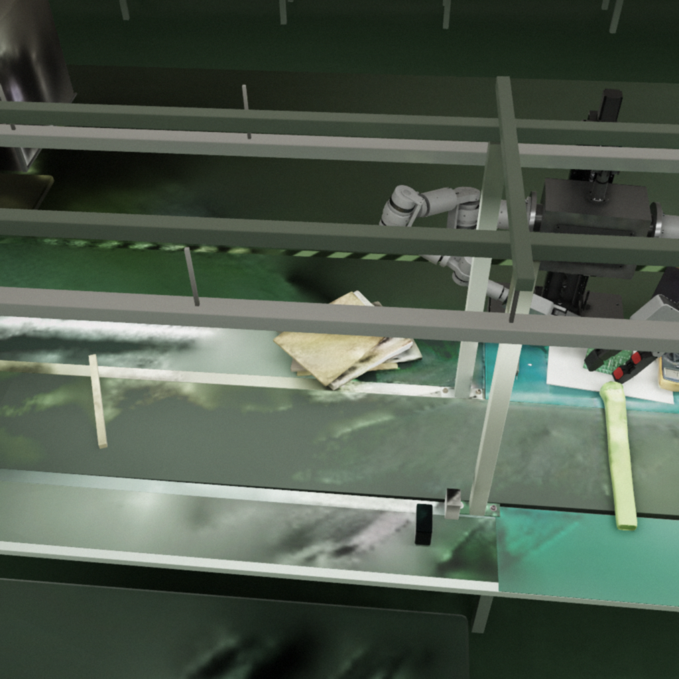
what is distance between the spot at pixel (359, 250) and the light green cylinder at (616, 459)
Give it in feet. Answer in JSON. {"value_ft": 3.7}
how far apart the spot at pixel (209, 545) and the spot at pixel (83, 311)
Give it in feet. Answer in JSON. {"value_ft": 2.6}
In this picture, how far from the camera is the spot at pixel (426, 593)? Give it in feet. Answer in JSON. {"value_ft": 9.0}
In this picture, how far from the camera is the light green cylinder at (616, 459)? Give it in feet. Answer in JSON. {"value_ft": 7.2}
